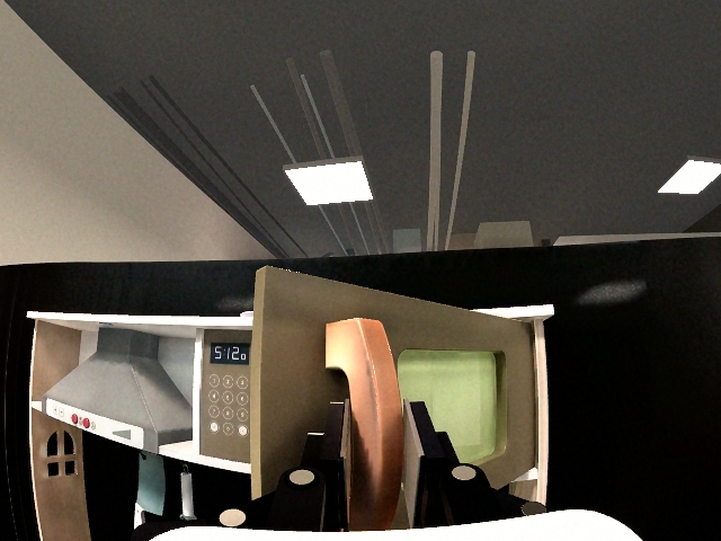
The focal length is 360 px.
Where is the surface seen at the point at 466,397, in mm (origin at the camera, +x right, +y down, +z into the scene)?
(68, 81, 214)

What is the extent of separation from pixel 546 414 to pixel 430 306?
6.30 inches

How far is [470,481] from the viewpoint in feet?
0.257

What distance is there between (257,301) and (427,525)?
0.319ft

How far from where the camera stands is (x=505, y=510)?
72 mm

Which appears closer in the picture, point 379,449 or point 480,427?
point 379,449

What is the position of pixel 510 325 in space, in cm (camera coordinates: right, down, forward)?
(11.3, 4.1, 25.5)

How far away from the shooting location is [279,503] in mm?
72

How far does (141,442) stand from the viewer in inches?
11.95

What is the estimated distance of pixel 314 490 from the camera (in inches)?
3.05

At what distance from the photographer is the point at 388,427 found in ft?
0.373

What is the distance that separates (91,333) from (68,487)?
0.273 m

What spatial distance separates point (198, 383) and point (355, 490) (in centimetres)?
25.6

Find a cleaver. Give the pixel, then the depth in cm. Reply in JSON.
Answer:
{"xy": [153, 496], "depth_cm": 35.4}

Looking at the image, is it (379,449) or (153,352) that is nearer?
(379,449)

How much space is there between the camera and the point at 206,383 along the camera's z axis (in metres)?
0.315

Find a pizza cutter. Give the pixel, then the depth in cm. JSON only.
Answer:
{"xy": [188, 508], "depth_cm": 33.9}

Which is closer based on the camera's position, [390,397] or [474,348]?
[390,397]

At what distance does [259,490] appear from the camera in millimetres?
109
